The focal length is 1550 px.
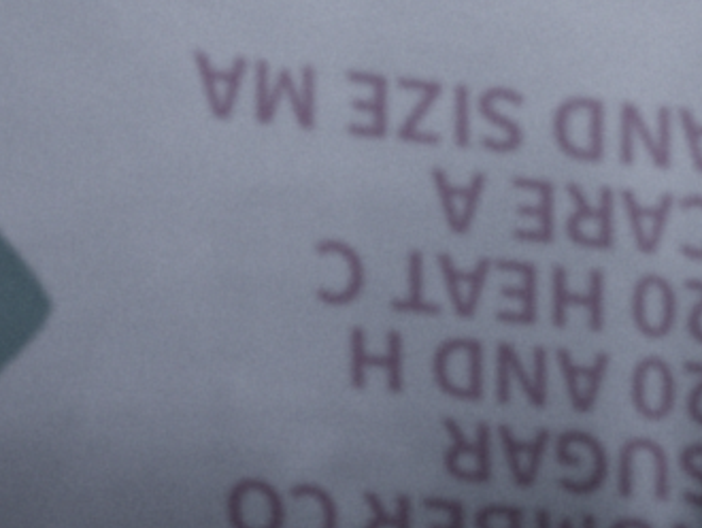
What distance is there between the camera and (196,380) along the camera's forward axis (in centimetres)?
8.1

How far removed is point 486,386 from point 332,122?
0.016 meters

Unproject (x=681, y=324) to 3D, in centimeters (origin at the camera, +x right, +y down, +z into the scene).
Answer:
(1.7, 0.3, 8.2)

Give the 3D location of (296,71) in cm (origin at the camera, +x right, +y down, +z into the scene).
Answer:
(-0.3, -1.0, 8.0)

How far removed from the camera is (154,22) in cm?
7.9

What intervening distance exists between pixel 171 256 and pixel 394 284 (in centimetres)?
1.2

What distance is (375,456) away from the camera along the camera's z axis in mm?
82

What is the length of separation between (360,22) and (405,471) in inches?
0.93

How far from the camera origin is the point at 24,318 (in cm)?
8.0

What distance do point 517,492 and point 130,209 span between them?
0.025 metres

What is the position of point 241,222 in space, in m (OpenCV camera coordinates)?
(-0.006, -0.002, 0.080)

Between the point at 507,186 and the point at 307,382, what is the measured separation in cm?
1.5

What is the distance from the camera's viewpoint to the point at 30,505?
81mm

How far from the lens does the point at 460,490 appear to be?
0.082 metres

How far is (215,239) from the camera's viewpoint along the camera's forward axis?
0.080 metres

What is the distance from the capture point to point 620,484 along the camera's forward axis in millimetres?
82

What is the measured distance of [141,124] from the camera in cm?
7.9
